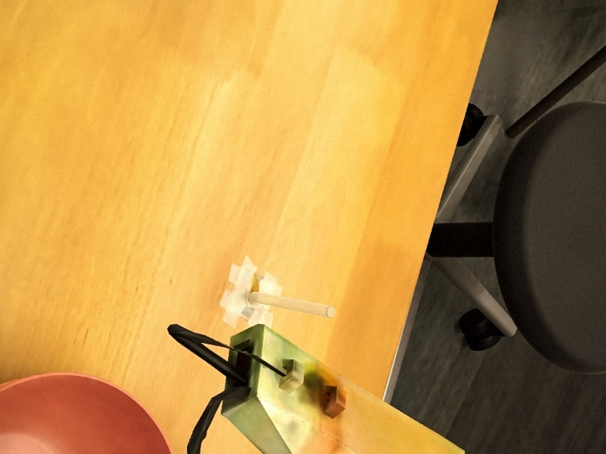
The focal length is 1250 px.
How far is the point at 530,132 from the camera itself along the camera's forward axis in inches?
60.42

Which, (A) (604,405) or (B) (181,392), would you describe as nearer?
(B) (181,392)

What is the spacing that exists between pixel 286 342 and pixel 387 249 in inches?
17.75

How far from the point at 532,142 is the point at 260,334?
1072mm

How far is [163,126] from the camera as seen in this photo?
0.821 metres

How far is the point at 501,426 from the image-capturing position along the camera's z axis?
2.158 m

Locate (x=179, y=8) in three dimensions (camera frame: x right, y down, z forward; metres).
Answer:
(-0.082, -0.145, 0.831)

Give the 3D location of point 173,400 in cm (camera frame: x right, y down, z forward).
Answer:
(-8.5, 11.4, 82.1)

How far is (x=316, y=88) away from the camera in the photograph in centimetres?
90.8

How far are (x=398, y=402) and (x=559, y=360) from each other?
49.8cm

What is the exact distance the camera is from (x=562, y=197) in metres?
1.513

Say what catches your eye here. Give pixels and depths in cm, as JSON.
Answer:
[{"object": "whitish rod", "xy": [301, 303], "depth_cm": 81.3}]

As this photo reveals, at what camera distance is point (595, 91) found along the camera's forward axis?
2351 millimetres

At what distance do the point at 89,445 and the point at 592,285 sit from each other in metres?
0.920

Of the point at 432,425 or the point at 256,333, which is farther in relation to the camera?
the point at 432,425

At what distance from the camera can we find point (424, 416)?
2.038m

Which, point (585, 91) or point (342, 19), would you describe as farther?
point (585, 91)

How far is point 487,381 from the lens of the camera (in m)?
2.137
